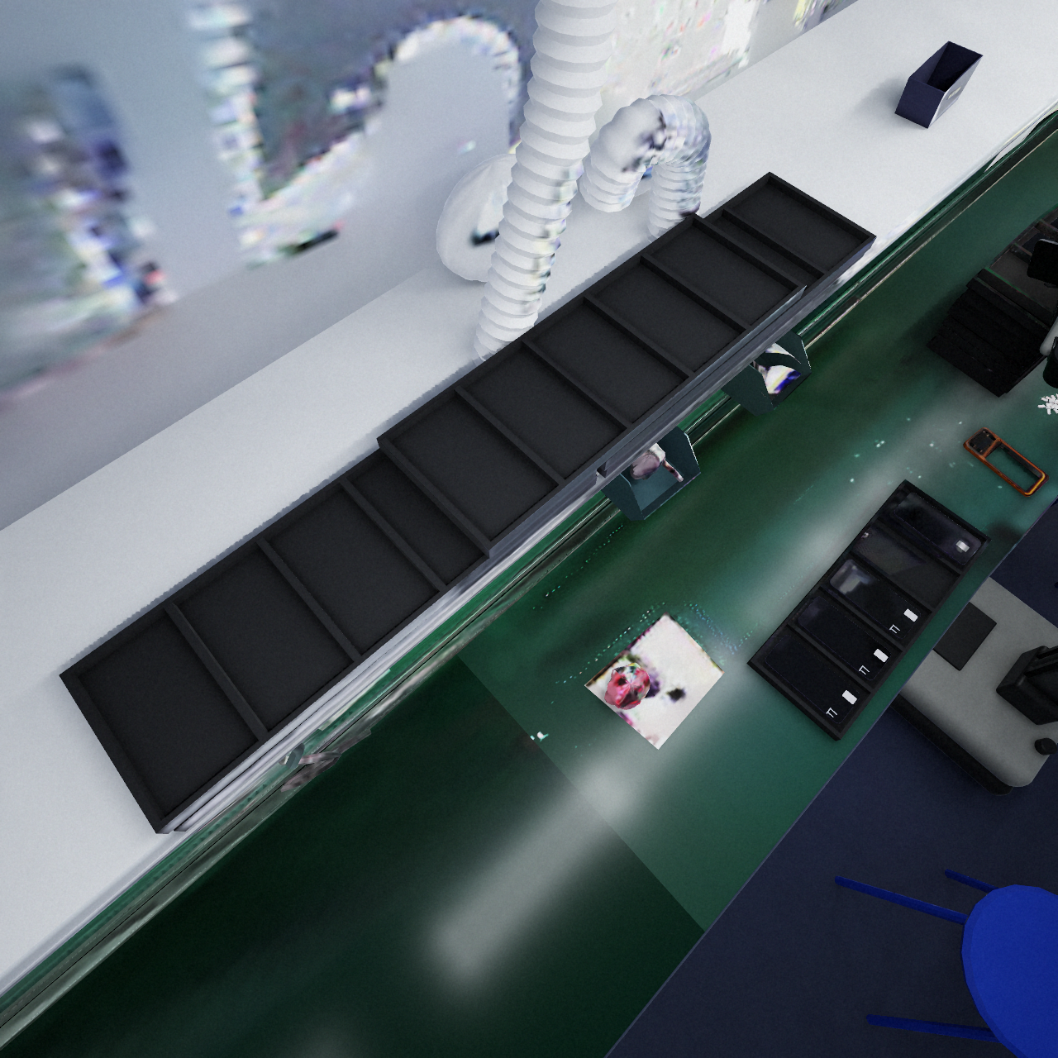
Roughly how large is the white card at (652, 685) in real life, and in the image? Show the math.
True size ~ 20.2 cm
Opposite edges: (621, 717), (696, 642)
Apparent size = sqrt((696 - 621)**2 + (717 - 642)**2) = 106 px
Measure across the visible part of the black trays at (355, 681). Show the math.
True size ~ 54.5 cm
Opposite edges: (178, 831), (596, 480)
Apparent size = sqrt((596 - 178)**2 + (831 - 480)**2) = 546 px
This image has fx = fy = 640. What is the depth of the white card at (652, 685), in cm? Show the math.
Depth = focal length * true size / apparent size = 640 * 20.2 / 106 = 122.0 cm
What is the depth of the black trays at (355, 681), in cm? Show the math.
Depth = focal length * true size / apparent size = 640 * 54.5 / 546 = 63.9 cm
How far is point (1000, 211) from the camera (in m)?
1.748
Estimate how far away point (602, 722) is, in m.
1.140
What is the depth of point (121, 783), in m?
0.613
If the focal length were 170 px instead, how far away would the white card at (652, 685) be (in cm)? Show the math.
Depth = focal length * true size / apparent size = 170 * 20.2 / 106 = 32.4 cm
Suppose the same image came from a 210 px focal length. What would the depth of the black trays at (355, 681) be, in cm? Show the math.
Depth = focal length * true size / apparent size = 210 * 54.5 / 546 = 21.0 cm
